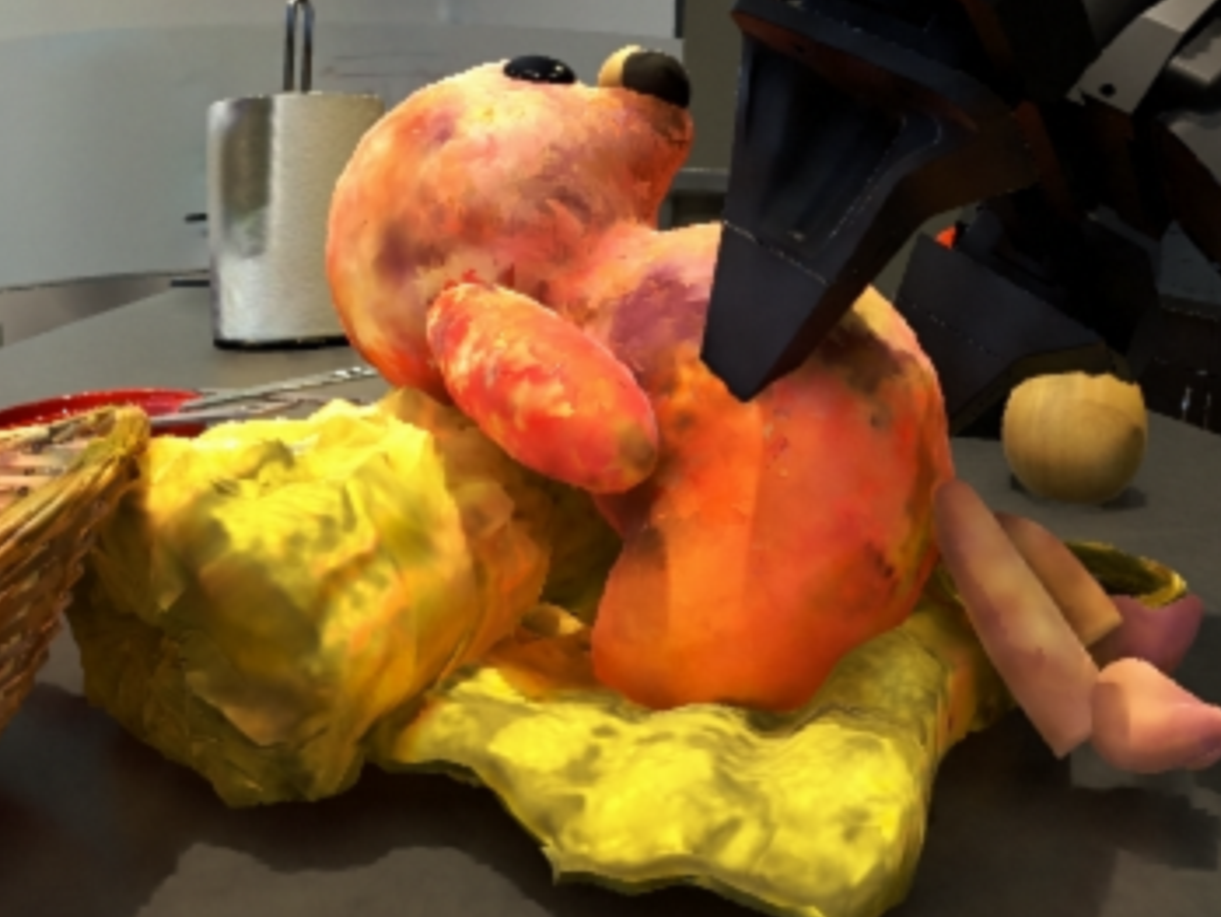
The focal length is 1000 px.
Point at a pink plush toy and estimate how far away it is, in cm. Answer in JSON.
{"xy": [533, 187], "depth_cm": 20.0}
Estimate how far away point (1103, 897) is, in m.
0.160
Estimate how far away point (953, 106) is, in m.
0.142
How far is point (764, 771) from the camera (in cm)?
15.6
